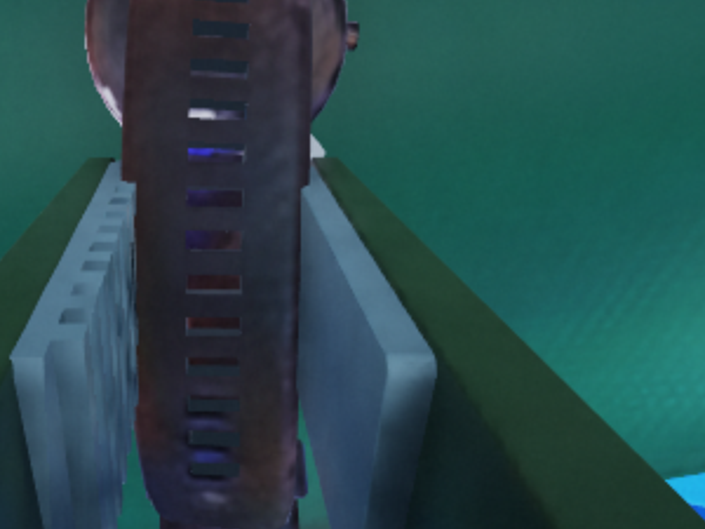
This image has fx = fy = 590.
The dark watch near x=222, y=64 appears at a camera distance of 3 inches.
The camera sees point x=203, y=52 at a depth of 3 inches.
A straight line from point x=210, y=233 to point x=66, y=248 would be 2 inches long.
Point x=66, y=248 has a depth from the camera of 2 inches.
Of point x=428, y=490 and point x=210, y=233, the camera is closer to point x=428, y=490.
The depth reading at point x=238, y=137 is 3 inches.
